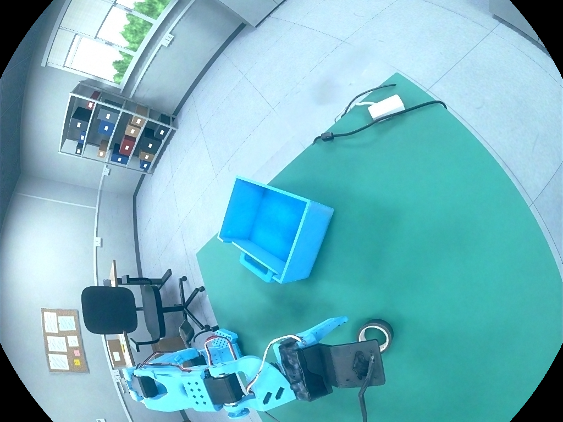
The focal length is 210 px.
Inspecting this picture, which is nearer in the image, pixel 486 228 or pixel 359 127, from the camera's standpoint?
pixel 486 228

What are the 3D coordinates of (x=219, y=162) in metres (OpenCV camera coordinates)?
(-0.581, -0.453, 1.905)

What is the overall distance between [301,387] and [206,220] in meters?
1.872

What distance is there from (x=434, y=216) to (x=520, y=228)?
0.444ft

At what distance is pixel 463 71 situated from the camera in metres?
0.698

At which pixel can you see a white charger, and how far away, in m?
[392, 105], 0.266 m

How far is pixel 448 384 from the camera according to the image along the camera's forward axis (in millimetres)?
163

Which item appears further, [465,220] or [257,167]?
[257,167]

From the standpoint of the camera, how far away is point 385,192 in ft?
0.923

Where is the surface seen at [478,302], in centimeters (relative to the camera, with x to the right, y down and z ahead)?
(25.2, 11.7, 17.4)

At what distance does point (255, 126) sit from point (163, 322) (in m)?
1.778

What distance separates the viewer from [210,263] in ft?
1.685

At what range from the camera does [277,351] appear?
0.205 meters

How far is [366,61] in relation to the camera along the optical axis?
1.095 metres

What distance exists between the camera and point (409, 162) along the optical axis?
26.3 cm

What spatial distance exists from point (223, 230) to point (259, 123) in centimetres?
146.3

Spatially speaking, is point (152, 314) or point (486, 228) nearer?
point (486, 228)

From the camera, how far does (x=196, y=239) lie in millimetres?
1973

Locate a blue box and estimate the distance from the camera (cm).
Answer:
[268, 237], 39.9 cm
